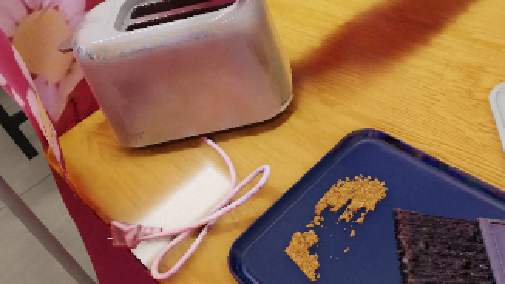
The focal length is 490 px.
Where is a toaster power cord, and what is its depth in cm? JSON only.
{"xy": [212, 218], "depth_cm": 49.3}
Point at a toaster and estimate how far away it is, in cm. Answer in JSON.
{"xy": [199, 56], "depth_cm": 53.1}
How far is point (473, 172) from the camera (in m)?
0.489
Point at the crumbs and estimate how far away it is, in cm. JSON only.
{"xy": [346, 190], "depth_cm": 50.0}
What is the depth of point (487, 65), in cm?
60.4
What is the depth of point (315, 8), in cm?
80.1
